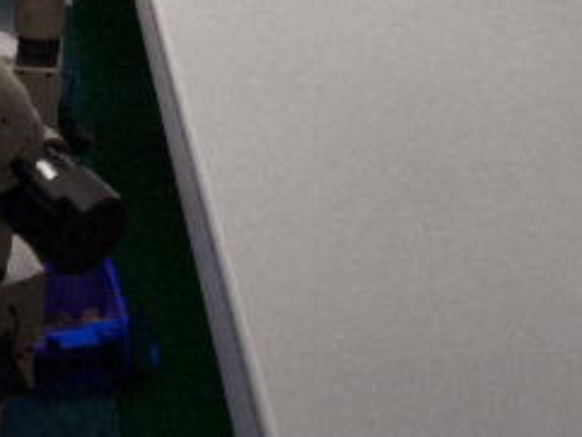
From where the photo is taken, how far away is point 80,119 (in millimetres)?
1702

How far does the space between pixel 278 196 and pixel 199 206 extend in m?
0.043

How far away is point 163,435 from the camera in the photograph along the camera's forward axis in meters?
1.180

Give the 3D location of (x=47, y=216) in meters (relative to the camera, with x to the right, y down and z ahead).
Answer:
(-0.138, -0.001, 0.760)

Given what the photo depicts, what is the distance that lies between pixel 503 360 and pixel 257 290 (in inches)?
3.72

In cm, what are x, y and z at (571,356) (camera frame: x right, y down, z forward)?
(9.8, 4.8, 49.5)

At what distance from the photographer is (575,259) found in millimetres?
552

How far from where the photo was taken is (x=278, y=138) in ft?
2.067

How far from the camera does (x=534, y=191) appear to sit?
0.599m

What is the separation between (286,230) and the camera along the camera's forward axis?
1.833 feet

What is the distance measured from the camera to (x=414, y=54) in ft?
2.377

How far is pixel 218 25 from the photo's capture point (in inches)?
29.40

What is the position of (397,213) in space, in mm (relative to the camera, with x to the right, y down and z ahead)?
(44, -2, 576)

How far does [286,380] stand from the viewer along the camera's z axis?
18.57 inches
